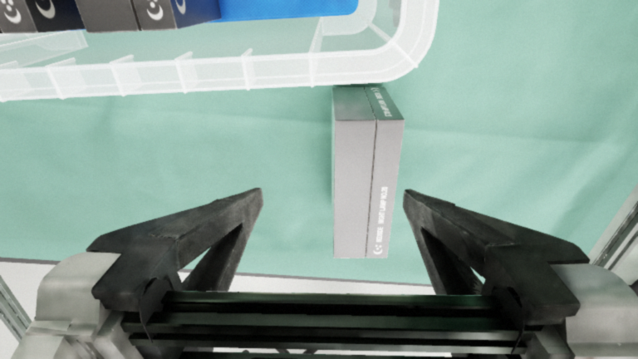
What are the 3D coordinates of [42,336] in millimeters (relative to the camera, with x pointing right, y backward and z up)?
(-67, -76, -38)

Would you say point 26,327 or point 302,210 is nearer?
point 302,210

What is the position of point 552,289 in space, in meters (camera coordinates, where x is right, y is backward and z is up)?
(0.056, -0.075, -0.026)

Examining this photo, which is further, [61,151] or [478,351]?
[61,151]

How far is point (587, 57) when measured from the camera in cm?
29.0

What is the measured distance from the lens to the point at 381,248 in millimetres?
297

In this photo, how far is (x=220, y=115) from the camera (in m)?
0.324

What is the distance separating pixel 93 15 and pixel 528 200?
17.31 inches

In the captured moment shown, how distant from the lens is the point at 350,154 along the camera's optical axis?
24.6 cm

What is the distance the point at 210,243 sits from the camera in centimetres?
11.4

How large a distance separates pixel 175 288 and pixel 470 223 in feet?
0.317

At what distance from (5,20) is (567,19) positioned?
1.332 feet

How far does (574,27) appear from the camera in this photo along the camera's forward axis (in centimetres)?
27.7

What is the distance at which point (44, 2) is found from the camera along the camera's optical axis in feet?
0.600

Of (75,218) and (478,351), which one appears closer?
(478,351)

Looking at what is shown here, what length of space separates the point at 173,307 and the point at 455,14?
302 millimetres

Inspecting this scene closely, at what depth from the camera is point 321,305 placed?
8.5cm

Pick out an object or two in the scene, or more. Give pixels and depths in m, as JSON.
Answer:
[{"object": "grey box", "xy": [355, 107], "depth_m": 0.254}]
